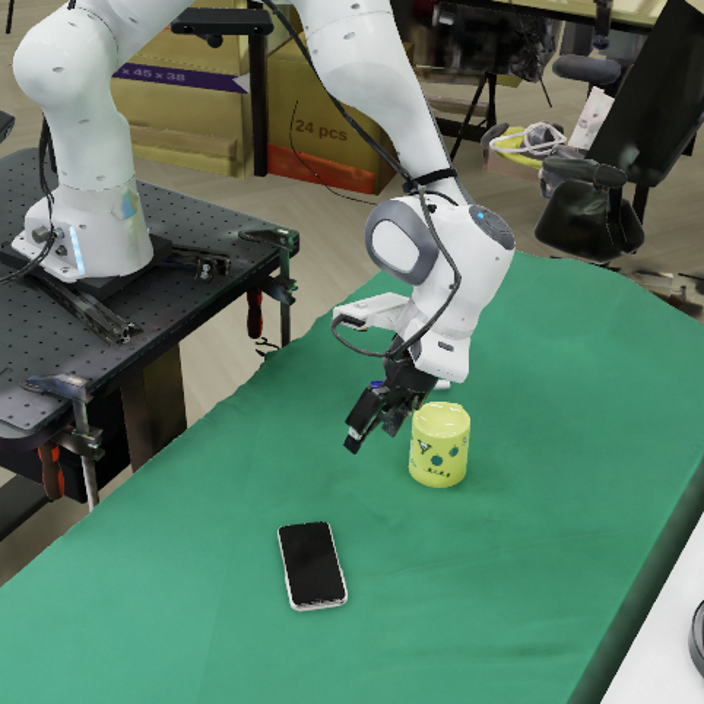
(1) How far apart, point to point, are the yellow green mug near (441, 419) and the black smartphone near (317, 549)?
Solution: 0.26 metres.
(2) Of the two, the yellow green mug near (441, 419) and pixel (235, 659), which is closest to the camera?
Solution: Pixel (235, 659).
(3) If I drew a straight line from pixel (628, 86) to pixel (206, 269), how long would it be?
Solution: 1.45 metres.
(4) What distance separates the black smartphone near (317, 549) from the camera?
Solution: 1.47 metres.
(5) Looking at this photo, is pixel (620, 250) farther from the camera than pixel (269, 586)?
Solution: Yep.
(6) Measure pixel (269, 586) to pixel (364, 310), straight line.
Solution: 0.39 metres.
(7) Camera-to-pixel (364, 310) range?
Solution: 1.35 metres.
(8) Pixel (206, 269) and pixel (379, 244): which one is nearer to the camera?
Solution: Pixel (379, 244).
